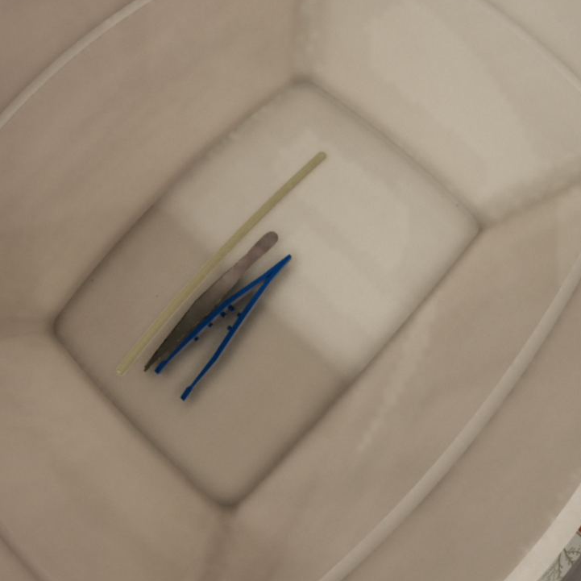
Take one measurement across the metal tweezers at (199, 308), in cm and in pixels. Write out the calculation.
Actual span ≈ 11.1 cm
Edge pixels: (149, 359), (276, 232)
Span in the image = √((276 - 149)² + (359 - 232)²) = 180 px
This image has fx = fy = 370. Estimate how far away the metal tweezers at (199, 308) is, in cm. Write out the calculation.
Depth = focal length × actual span / span in the image = 370 × 11.1 / 180 = 22.8 cm
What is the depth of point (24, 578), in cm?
8.1
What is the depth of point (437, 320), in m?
0.185
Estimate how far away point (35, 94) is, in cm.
9.8
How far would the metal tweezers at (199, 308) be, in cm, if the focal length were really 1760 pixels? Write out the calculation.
Depth = focal length × actual span / span in the image = 1760 × 11.1 / 180 = 108.5 cm
